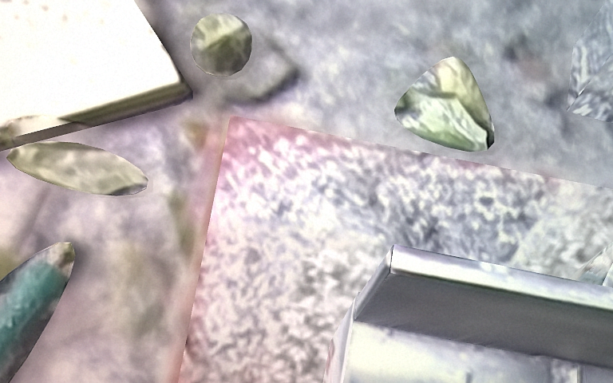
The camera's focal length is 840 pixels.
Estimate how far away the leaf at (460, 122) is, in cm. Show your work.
Actual size ≈ 6.1 cm
Opposite edges: (417, 79), (488, 149)
Size in pixels = sqrt((488 - 417)^2 + (149 - 79)^2) = 100 px
Depth = focal length * actual size / size in pixels = 840 * 6.1 / 100 = 51.2 cm
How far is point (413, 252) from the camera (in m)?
0.301
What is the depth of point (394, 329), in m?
0.356
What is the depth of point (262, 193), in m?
0.471
